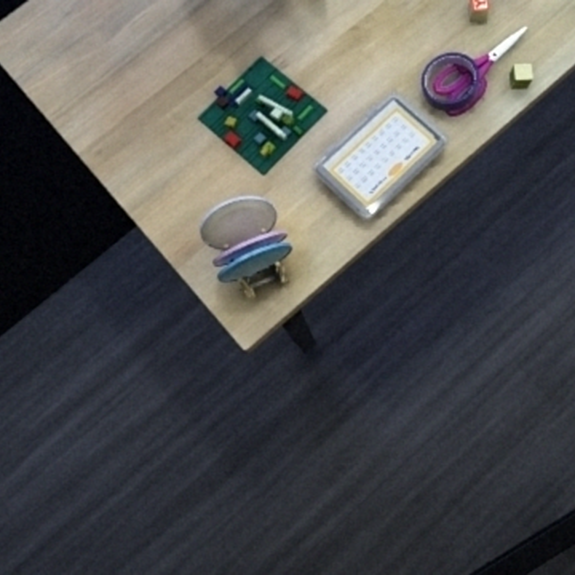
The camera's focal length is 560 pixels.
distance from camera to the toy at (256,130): 0.949 m.
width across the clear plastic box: 0.131 m.
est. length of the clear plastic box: 0.194 m.
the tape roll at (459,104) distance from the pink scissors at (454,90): 0.044 m.
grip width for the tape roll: 0.093 m.
